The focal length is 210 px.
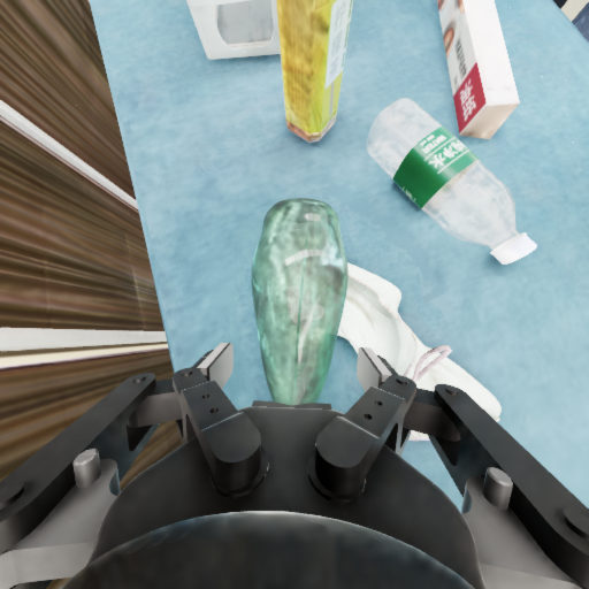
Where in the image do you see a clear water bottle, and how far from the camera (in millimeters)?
[449, 169], 225 millimeters

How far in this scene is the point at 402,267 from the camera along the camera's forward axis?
0.876ft

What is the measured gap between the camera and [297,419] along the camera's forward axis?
74 mm

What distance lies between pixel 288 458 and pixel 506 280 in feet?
1.10

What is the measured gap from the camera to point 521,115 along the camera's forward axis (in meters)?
0.30

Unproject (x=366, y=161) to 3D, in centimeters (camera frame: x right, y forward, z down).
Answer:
(10.2, 29.8, -18.8)

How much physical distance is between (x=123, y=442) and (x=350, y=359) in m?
0.22

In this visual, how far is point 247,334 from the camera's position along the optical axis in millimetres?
260

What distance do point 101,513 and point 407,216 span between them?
0.34 meters

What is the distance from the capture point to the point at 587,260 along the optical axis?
0.26m

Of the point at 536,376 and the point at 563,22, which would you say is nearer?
the point at 536,376

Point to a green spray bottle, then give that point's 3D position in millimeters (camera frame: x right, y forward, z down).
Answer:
(304, 323), at (8, 173, 24)

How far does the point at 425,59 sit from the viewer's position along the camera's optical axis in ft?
1.07

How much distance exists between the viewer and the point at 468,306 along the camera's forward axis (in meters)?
0.26

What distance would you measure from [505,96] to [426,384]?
36.1 cm

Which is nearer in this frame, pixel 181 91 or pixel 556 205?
pixel 556 205

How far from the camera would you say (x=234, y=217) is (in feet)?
0.95

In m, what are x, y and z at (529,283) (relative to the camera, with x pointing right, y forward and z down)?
(0.286, 0.257, -0.013)
